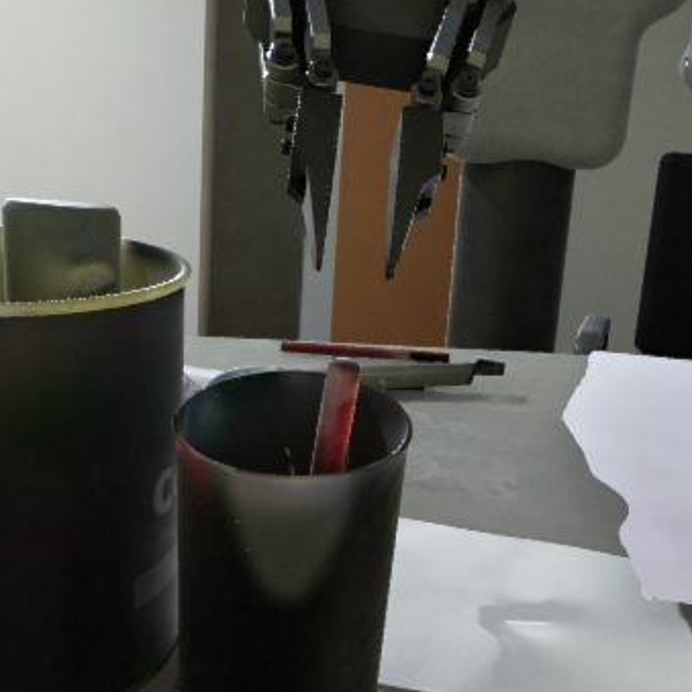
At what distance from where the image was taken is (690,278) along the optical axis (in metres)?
2.013

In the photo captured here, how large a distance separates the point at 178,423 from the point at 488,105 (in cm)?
78.7

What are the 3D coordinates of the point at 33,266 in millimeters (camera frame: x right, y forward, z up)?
(-99, 315, 25)

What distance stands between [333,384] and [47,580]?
11.4cm

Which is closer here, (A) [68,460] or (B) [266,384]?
(A) [68,460]

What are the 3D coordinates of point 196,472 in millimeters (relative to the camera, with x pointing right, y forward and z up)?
(-40, 261, -34)

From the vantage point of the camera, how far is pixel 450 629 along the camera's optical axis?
14.67 inches

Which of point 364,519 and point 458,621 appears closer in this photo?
point 364,519

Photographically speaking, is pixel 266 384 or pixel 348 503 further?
pixel 266 384

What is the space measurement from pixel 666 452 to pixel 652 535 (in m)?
0.138

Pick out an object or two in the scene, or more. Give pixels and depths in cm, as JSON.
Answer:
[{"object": "red pen", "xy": [335, 394], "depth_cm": 24.7}, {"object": "black cylindrical container", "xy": [307, 560], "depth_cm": 26.1}]

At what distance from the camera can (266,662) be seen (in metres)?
0.273

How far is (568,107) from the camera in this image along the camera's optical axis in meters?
0.990

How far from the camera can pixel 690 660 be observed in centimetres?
35.9

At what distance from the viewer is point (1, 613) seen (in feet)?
0.951

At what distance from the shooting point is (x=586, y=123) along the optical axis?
3.265 feet

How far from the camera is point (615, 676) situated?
1.139 ft

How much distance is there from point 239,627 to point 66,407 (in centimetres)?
8.0
